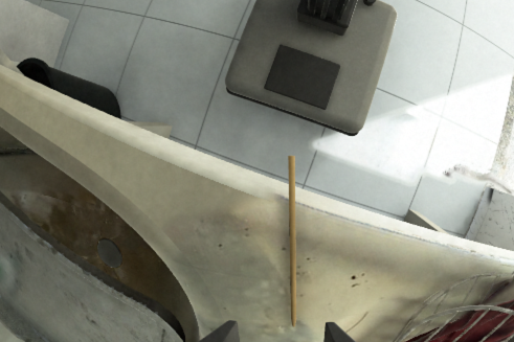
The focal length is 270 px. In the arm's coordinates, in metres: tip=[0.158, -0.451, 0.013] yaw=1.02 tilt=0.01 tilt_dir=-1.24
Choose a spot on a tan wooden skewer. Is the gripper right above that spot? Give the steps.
Tan wooden skewer: pixel (291, 212)
Going straight down, the gripper lands at: (286, 254)
Offset right in the picture ≈ 0.003 m
Offset up in the picture ≈ 0.026 m
Picture right, in the arm's axes = (cos(yaw), sin(yaw)) = (cos(1.02), sin(1.02)) = (0.523, 0.852)
Picture up, in the arm's axes = (-sin(yaw), cos(yaw)) = (-0.852, 0.523)
Move = offset right · picture right + offset up · picture up = 0.003 · (0.523, 0.852) + 0.026 · (-0.852, 0.523) = (-0.021, 0.016) m
Target = tip + move = (0.158, -0.451) + (-0.021, 0.016) = (0.137, -0.435) m
Length of the move = √((-0.021)² + 0.016²) = 0.026 m
Lined up (within 0.02 m)? 0.026 ≥ 0.02, so no
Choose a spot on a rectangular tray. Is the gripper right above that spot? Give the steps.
Rectangular tray: pixel (63, 323)
Going straight down, the gripper lands at: (286, 254)
Offset right in the picture ≈ -0.296 m
Offset up in the picture ≈ -0.178 m
Picture right, in the arm's axes = (cos(yaw), sin(yaw)) = (cos(1.02), sin(1.02)) = (0.523, 0.852)
Picture up, in the arm's axes = (-sin(yaw), cos(yaw)) = (-0.852, 0.523)
Move = offset right · picture right + offset up · picture up = -0.296 · (0.523, 0.852) + (-0.178) · (-0.852, 0.523) = (-0.003, -0.345) m
Target = tip + move = (0.158, -0.451) + (-0.003, -0.345) = (0.155, -0.796) m
Length of the move = √((-0.003)² + (-0.345)²) = 0.345 m
Lined up (within 0.02 m)? 0.345 ≥ 0.02, so no
